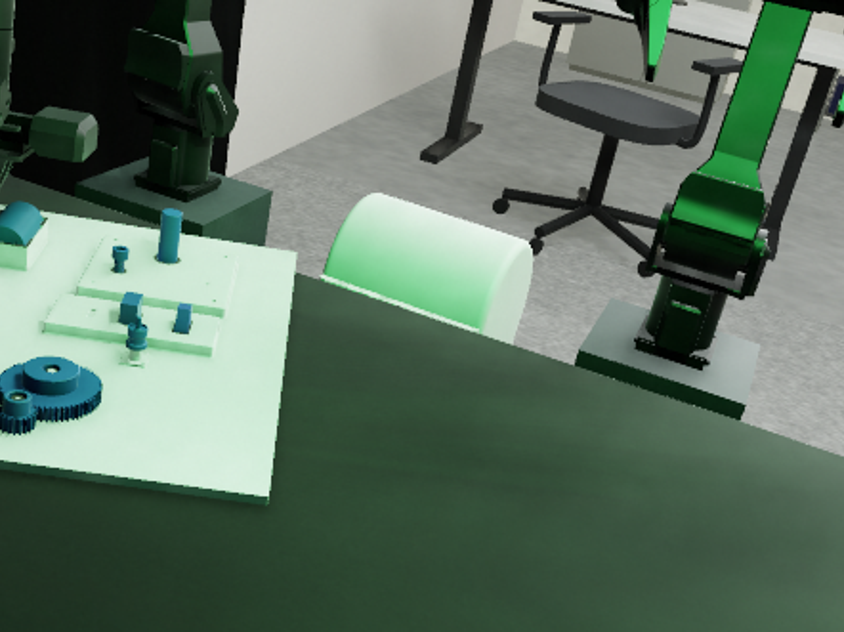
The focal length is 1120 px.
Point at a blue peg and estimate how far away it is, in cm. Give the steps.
Pixel: (170, 224)
Edges: (166, 263), (172, 208)
Size in the image = √((172 - 166)² + (263 - 208)²) = 55 px
True size ≈ 4.4 cm
Distance = focal length × true size / size in the image = 1120 × 4.4 / 55 = 89.6 cm
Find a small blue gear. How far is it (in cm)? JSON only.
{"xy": [18, 417], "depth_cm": 65.5}
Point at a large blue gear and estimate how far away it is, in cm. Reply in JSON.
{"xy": [75, 392], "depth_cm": 69.2}
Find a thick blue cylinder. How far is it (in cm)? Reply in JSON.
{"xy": [6, 224], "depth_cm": 84.6}
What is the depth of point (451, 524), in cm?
66.8
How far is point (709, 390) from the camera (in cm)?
90.9
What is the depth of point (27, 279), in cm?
84.5
